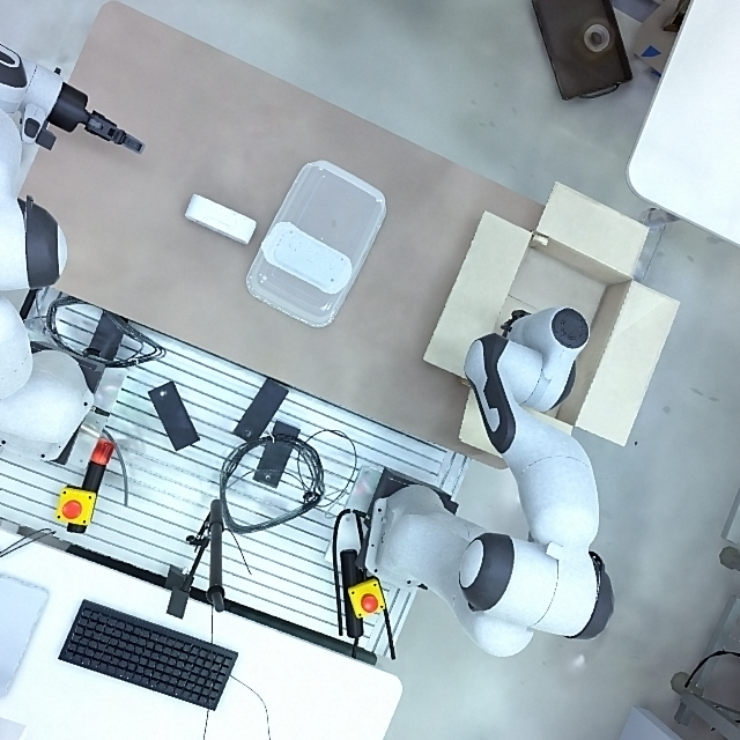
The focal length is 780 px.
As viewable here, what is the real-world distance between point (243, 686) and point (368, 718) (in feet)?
0.991

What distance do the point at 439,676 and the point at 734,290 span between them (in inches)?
68.94

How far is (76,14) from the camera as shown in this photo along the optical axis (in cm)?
243.8

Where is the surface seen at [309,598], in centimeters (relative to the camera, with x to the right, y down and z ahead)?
(-14.5, 54.4, 185.2)

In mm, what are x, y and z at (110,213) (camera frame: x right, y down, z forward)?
(-537, -324, 1609)

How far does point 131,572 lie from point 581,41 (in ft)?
7.494

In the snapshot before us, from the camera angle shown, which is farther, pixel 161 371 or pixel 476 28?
pixel 476 28

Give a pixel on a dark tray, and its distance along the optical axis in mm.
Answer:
(576, 71), 2729 mm

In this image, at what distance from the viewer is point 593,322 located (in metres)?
1.795

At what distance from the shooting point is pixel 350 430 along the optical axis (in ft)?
6.096

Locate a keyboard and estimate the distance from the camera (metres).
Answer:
(175,670), 1.703 metres

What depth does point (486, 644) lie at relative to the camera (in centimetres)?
110.7

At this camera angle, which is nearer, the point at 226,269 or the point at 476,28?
the point at 226,269

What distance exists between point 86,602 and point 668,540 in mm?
2060

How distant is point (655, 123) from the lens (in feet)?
5.994

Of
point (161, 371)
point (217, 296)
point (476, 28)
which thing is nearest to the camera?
point (217, 296)

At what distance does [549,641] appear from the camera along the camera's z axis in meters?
2.760

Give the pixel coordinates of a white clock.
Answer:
[212,212]

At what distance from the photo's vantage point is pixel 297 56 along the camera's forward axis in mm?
2561

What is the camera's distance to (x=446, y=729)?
8.857 feet
